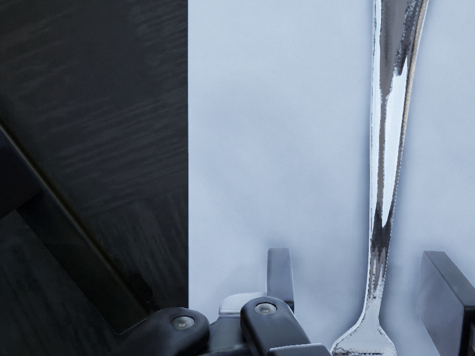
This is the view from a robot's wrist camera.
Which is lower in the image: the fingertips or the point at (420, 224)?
the fingertips
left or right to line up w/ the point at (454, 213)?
right
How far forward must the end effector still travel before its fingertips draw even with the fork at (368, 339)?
about 10 mm
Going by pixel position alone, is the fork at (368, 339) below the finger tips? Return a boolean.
true
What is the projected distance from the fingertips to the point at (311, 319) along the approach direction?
about 14 mm
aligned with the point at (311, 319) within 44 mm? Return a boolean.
true
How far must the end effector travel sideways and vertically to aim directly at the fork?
right: 8 mm / down: 30 mm
